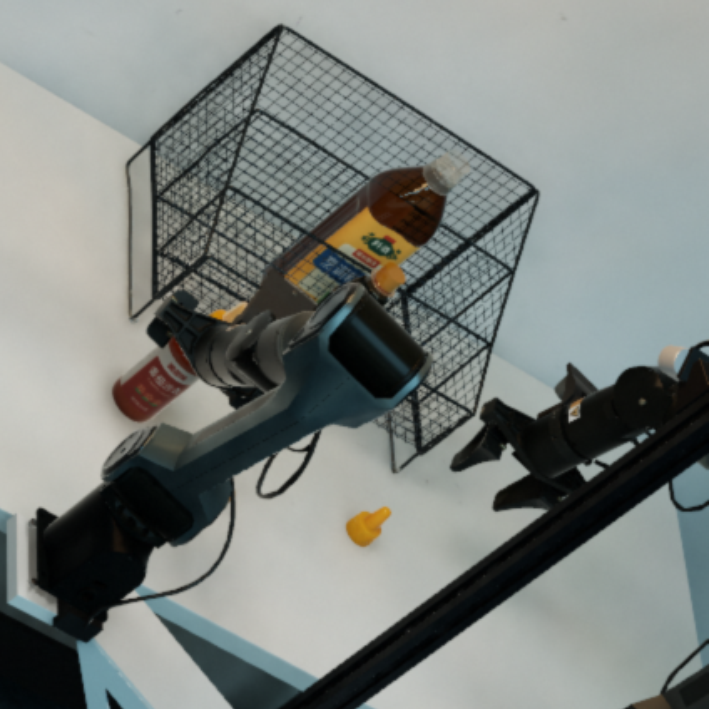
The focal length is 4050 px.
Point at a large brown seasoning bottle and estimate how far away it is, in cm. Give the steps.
Position in the image: (397, 209)
Opposite edges: (346, 255), (463, 155)
Span in the image = sqrt((463 - 346)**2 + (255 - 155)**2) = 154 px
Physical span ~ 15.1 cm
Distance = focal length * physical span / span in the image = 4050 * 15.1 / 154 = 397.1 cm
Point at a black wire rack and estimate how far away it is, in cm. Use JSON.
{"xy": [278, 30], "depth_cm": 395.7}
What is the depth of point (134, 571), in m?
3.550
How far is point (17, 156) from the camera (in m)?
3.971
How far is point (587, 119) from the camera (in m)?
4.114
